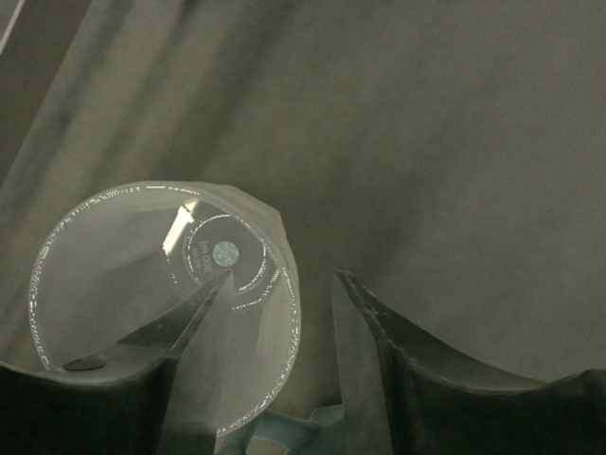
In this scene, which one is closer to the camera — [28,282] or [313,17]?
[313,17]

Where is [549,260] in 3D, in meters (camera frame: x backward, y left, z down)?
(-0.215, -0.120, 0.016)

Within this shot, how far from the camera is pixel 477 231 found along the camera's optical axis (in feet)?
0.704

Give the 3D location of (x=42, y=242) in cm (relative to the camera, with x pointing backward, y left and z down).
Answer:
(-22.7, 13.4, 0.8)

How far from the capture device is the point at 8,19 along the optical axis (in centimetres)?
20.8

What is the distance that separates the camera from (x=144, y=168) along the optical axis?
217 millimetres

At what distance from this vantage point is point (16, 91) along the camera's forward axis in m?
0.149

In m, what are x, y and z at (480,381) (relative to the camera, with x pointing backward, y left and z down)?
(-0.062, -0.025, 0.022)

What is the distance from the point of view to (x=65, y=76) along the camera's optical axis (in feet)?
0.694

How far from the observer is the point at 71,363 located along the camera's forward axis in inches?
2.75

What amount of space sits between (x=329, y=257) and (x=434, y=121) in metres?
0.082

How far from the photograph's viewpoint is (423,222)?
215mm

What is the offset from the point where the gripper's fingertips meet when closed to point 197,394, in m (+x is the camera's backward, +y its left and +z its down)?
(0.049, 0.016, 0.023)

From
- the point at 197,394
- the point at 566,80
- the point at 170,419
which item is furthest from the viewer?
the point at 566,80

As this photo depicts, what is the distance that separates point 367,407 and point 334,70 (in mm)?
156

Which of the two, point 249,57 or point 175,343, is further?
point 249,57

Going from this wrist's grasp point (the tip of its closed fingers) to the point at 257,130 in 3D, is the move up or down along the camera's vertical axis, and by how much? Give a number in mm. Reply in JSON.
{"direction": "up", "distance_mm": 59}

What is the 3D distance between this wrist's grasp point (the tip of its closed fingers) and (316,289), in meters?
0.086

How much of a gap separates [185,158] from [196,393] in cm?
14.6

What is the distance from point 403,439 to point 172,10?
0.202m

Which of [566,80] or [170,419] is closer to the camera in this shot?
[170,419]

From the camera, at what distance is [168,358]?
2.93 inches

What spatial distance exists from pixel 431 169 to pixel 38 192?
195 mm

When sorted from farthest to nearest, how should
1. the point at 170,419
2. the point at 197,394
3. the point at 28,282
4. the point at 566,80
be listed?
the point at 28,282, the point at 566,80, the point at 197,394, the point at 170,419

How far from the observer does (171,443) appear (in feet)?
0.238

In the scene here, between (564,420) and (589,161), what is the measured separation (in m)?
0.210

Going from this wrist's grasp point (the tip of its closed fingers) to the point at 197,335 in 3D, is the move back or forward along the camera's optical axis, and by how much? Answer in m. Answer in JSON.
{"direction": "back", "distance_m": 0.052}
